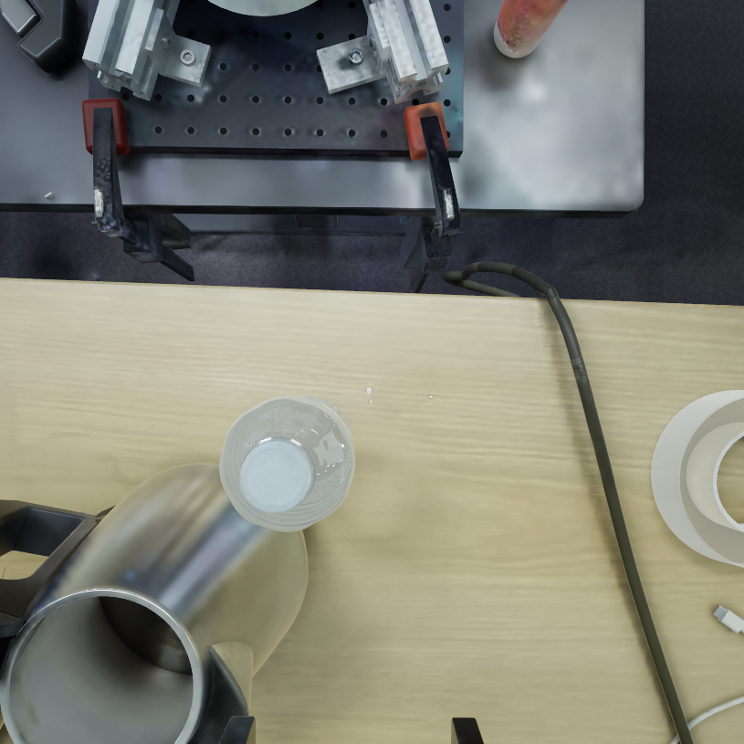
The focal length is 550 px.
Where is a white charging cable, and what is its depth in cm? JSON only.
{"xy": [722, 612], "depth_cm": 40.2}
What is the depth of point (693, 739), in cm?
40.5
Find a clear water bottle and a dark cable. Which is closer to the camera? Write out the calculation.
Clear water bottle: at (326, 424), depth ~ 24.5 cm
Dark cable: at (562, 317), depth ~ 38.8 cm
Compare the depths: 24.5 < 38.8
Answer: clear water bottle
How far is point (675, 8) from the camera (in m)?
1.202
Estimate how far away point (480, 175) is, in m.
0.451
